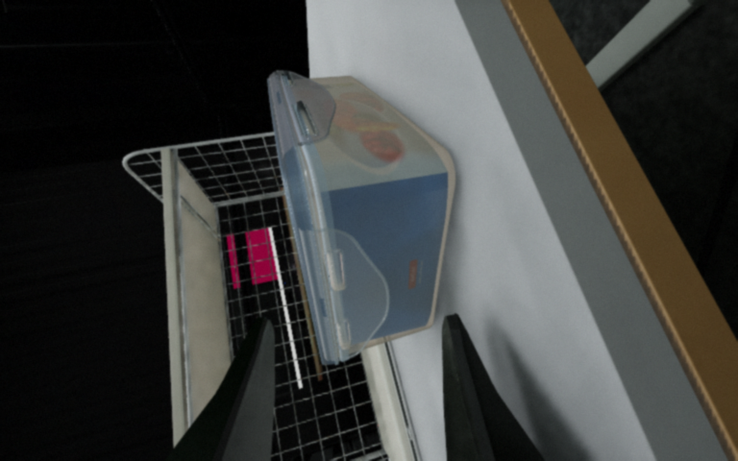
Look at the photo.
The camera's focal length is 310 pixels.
**Question:** What distance separates point [645, 89] from the camera? Tell me briefly.
**Answer:** 588 mm or so.

**Question:** Find the depth of point [222, 22]. Tell me briefly.
**Answer:** 1300 mm or so.

**Question:** The shelf board near [383, 385] and point [678, 141]: which one is nearer to the camera? Answer in a sentence.
**Answer:** The shelf board near [383, 385] sits closer.

**Question:** Quick sanity check: point [141, 15] more than 630 mm out from the camera?
**Answer:** Yes.

**Question:** Looking at this photo, would you say point [198, 114] is nearer to the camera than point [307, 76]?
**Answer:** Yes.

**Question:** Quick check: how far is the shelf board near [383, 385] from point [222, 22]? Tell me briefly.
**Answer:** Roughly 1563 mm in a straight line.

**Question:** Please tell me the depth of point [27, 5] as seen from the camera. Answer in a sentence.
**Answer:** Point [27, 5] sits about 1099 mm away.

**Question:** Could you work out the distance between point [27, 5] and point [307, 76]? Tell me briefly.
**Answer:** approx 1038 mm

